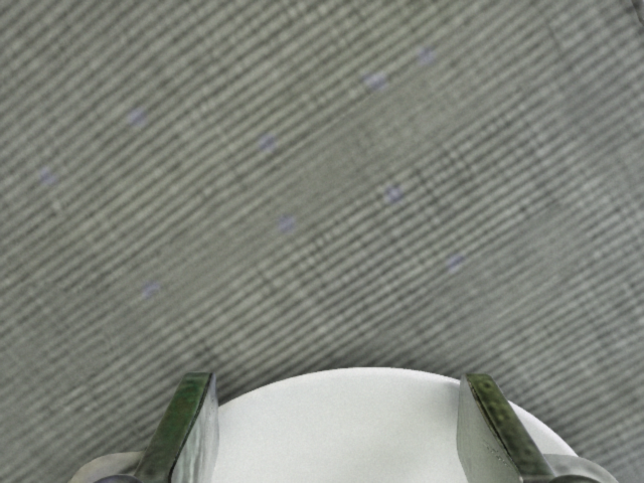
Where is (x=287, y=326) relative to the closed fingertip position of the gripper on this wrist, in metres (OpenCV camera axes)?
(-0.013, -0.016, 0.008)

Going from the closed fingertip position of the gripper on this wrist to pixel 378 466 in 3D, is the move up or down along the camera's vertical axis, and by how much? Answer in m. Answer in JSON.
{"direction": "down", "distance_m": 0.020}

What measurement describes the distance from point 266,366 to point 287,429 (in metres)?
0.017

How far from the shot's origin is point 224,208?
126 millimetres

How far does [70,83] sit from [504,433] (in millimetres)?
121

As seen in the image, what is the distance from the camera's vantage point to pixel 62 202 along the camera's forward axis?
125 millimetres

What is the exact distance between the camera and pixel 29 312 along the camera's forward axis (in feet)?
0.432

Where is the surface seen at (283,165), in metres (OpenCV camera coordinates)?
(-0.009, -0.019, 0.123)

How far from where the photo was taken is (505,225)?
128mm

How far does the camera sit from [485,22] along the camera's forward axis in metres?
0.116

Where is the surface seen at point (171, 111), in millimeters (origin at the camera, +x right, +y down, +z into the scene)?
(-36, -31, 120)

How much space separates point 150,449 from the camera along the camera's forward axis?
9.1cm

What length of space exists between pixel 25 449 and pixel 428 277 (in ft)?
0.398

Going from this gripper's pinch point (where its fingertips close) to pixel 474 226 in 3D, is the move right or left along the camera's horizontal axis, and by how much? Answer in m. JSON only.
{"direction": "right", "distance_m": 0.035}

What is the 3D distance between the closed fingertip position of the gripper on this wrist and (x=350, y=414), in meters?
0.006

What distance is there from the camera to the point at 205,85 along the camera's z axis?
0.119 meters

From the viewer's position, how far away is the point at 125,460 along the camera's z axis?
92mm

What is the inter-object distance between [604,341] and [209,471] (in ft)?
0.348

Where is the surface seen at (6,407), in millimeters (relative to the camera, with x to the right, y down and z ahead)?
(-86, 45, 138)

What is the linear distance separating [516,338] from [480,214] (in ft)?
0.117

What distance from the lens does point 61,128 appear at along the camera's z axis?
121mm

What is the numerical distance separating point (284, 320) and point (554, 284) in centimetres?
7.1
